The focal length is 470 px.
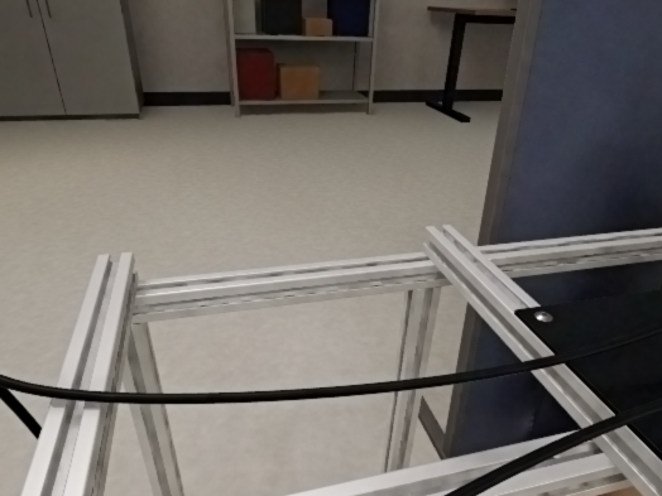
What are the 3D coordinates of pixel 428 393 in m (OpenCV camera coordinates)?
(0.229, 0.343, 1.064)

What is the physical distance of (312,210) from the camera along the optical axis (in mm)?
2000

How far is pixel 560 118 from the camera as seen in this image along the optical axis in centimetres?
64.9

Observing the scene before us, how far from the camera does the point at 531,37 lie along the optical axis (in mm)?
592

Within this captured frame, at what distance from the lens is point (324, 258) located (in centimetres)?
162.9

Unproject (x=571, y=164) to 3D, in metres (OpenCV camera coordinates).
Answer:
(0.349, -0.116, 0.684)

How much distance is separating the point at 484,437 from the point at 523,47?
68.2 cm

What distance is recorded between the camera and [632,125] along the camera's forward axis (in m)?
0.684

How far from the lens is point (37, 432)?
8.23 inches

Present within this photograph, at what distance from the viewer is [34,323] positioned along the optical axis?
1.255 metres

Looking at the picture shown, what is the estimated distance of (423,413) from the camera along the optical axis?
986 mm

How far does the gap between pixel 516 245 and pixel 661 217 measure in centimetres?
57.7

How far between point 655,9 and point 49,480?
79.3 centimetres

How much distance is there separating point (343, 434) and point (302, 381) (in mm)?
179

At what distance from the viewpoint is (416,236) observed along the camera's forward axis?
70.99 inches

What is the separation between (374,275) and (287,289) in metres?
0.060

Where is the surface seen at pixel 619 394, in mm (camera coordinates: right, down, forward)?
(120, 62, 188)
